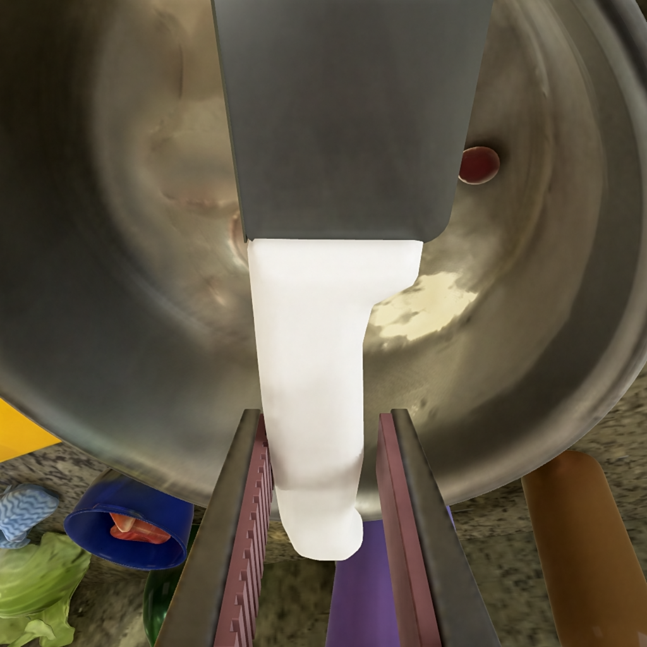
The camera's distance to the small red tomato scrap located at (483, 159) is greater than its distance to the kitchen knife located at (342, 160) by 146mm.
Taking depth into account, the small red tomato scrap located at (483, 159) and the kitchen knife located at (342, 160) are 170mm apart.
A straight line from point (627, 53) to point (45, 321) would be 239mm long.
